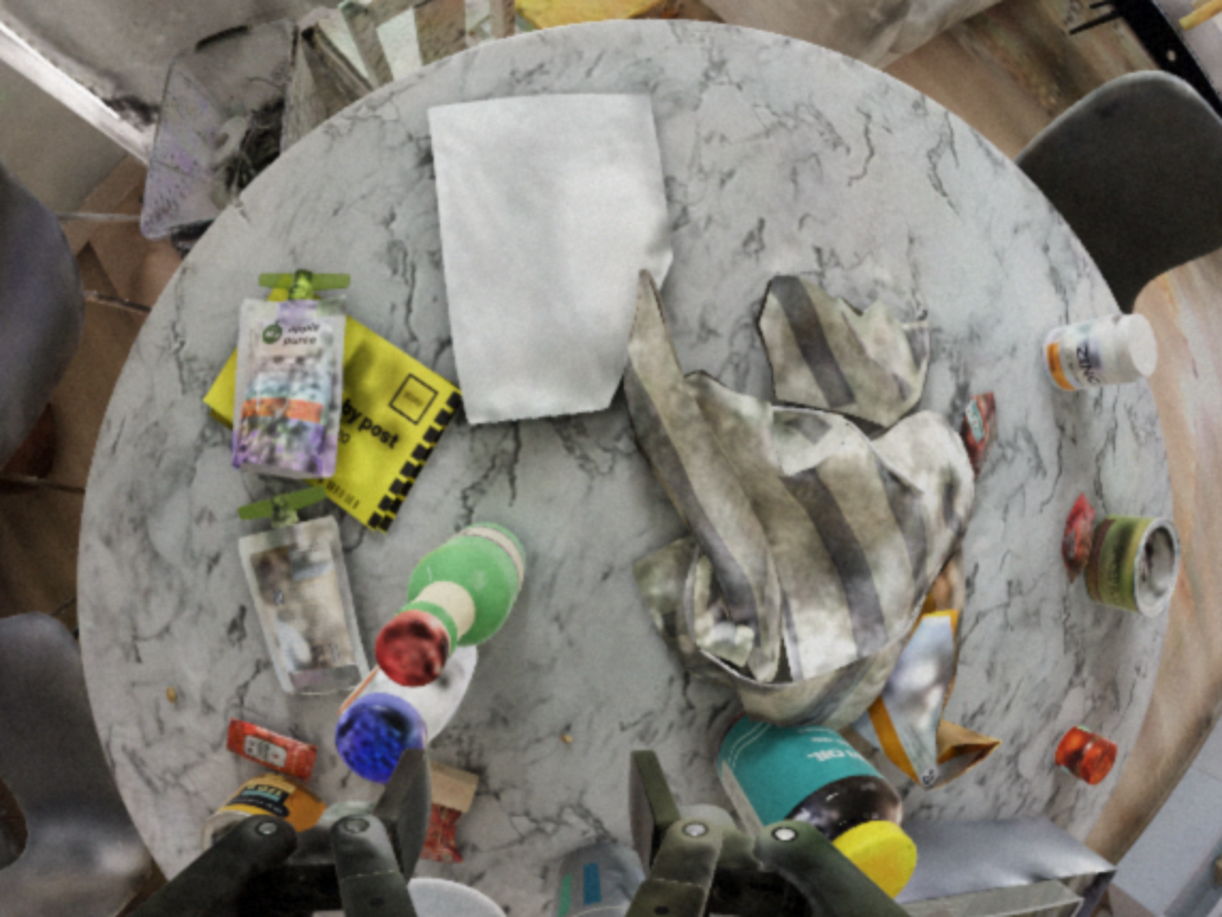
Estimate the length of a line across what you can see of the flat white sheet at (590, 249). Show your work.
Actual span ≈ 14.1 cm
Endpoints: (444, 266), (670, 240)
Span in pixels = √((670 − 444)² + (266 − 240)²) = 227 px
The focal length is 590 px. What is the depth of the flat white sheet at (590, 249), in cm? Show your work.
Depth = focal length × actual span / span in pixels = 590 × 14.1 / 227 = 36.6 cm
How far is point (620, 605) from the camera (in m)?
0.36
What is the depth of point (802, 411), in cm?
30.7
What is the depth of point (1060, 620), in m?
0.36
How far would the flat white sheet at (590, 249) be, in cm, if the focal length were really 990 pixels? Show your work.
Depth = focal length × actual span / span in pixels = 990 × 14.1 / 227 = 61.5 cm
